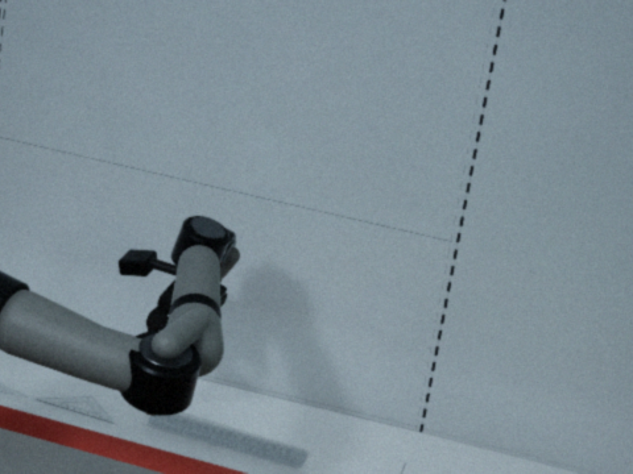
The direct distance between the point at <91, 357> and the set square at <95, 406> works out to 0.5 m.
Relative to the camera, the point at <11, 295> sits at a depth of 2.4 m.
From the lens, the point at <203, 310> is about 2.5 m away.
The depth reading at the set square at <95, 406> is 2.9 m.
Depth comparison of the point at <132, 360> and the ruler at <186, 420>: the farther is the ruler at <186, 420>.
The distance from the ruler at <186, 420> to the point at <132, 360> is 0.5 m.
